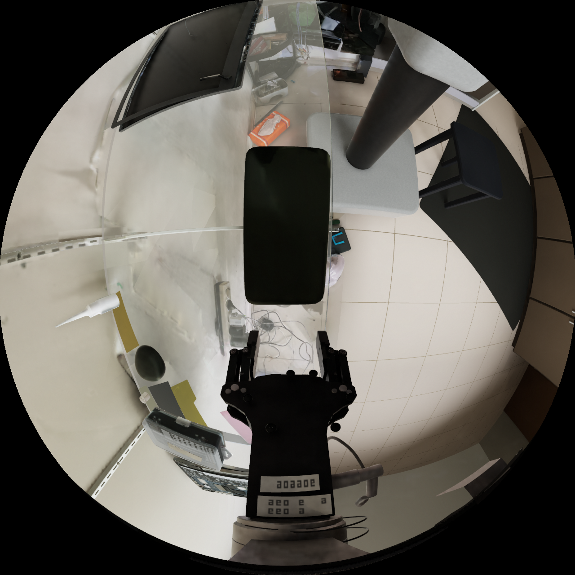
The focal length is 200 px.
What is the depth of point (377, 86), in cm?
25.6
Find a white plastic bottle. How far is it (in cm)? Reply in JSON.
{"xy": [107, 302], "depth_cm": 21.2}
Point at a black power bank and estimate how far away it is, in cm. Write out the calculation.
Pixel: (280, 228)
Opposite edges: (243, 225), (329, 225)
Size in pixels = 329 - 243 = 86 px
True size: about 8.0 cm
Depth = focal length * true size / size in pixels = 200 * 8.0 / 86 = 18.6 cm
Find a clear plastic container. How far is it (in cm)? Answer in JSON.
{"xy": [205, 447], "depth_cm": 23.9}
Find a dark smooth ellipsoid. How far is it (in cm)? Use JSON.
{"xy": [145, 367], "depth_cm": 22.9}
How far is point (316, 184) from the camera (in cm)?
16.4
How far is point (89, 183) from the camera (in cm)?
17.1
